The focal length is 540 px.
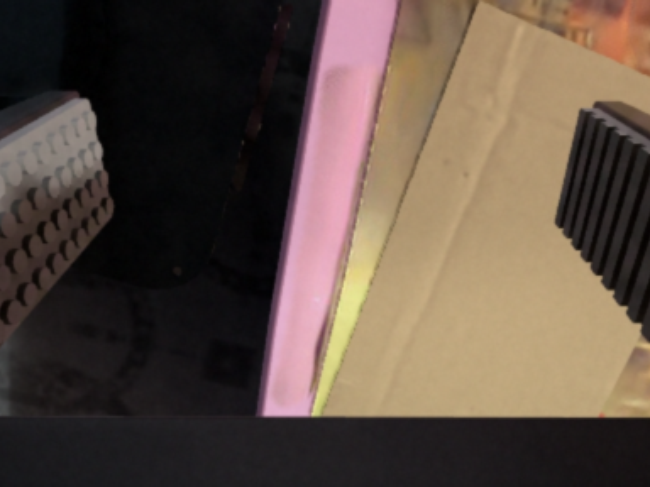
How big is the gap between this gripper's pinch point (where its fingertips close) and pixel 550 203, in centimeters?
13.7

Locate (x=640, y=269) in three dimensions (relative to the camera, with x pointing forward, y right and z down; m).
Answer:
(0.071, 0.042, 0.004)

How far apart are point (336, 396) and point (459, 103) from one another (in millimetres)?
133

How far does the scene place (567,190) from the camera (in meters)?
0.094

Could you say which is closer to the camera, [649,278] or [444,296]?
[649,278]

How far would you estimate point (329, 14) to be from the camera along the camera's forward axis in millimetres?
200

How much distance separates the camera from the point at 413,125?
0.207m

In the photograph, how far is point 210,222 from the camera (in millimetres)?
675

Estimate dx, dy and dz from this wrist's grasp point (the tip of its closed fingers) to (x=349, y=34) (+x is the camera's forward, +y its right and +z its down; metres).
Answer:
(0.095, 0.006, -0.058)

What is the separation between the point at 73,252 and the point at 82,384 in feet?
3.476

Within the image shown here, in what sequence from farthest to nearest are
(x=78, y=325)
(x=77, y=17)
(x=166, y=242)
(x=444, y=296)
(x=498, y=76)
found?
(x=78, y=325) → (x=166, y=242) → (x=77, y=17) → (x=444, y=296) → (x=498, y=76)

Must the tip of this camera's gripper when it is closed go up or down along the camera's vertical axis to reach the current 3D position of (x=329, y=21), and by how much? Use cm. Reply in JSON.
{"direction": "up", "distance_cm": 6.2}

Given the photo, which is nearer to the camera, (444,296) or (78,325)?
(444,296)

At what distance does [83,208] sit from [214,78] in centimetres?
57.8

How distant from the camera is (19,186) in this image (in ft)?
0.238

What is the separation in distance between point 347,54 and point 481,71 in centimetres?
5.1

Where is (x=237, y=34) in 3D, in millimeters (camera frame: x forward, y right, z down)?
(618, -98, -237)

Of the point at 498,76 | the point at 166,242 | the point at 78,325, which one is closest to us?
the point at 498,76

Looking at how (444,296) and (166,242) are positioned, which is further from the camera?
(166,242)

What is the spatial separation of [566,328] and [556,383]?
1.01 inches

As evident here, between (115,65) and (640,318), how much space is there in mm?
661

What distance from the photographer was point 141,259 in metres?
0.689

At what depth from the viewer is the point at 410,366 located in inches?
9.11

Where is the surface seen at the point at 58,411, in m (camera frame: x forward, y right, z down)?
(1.042, -0.499, 0.317)

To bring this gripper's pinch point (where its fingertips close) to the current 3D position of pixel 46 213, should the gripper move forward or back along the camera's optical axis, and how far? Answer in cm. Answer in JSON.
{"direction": "back", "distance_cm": 2.8}

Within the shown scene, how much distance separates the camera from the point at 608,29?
197mm

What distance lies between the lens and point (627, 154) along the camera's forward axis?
0.244ft
